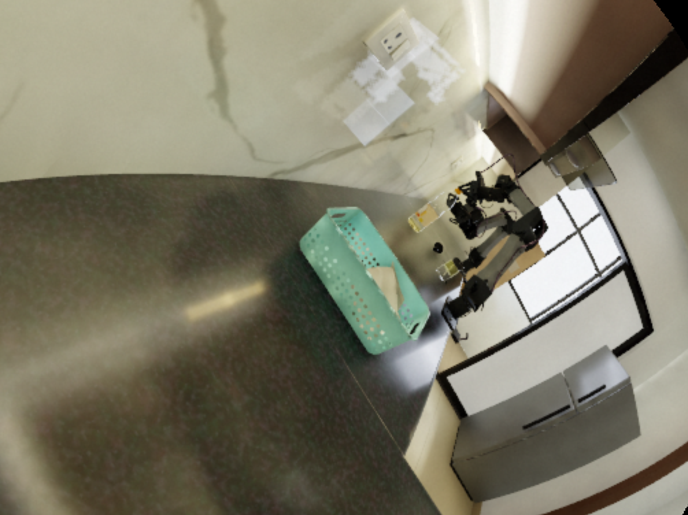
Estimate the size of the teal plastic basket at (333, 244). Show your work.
Physical size ≈ 24.6 cm
Opposite edges: (323, 215), (406, 342)
Size in the image = √((406 − 323)² + (342 − 215)²) = 152 px
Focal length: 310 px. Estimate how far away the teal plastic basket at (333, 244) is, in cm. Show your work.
Depth = focal length × physical size / size in the image = 310 × 24.6 / 152 = 50.2 cm
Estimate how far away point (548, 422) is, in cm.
153.7
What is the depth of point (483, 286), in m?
0.85
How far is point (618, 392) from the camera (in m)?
1.21
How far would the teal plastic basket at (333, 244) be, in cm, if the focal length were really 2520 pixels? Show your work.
Depth = focal length × physical size / size in the image = 2520 × 24.6 / 152 = 407.8 cm
